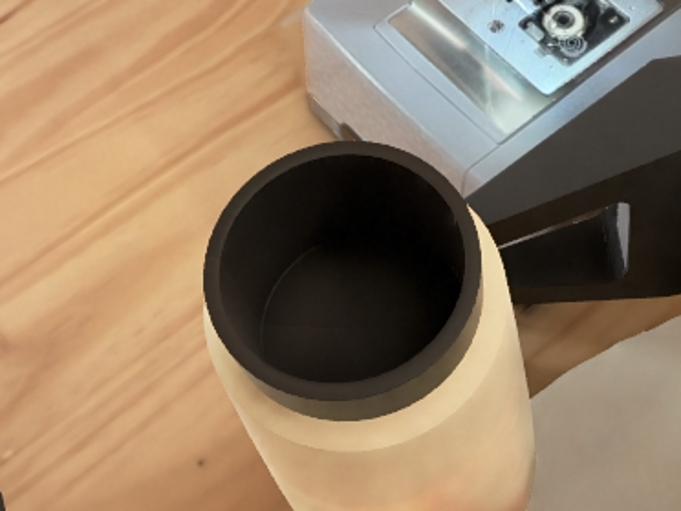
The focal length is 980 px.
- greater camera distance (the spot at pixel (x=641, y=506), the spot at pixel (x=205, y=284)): spot at pixel (x=641, y=506)
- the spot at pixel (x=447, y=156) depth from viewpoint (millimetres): 432
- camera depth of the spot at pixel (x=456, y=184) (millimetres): 442
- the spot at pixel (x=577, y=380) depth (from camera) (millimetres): 472
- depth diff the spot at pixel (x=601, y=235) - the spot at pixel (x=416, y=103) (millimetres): -231
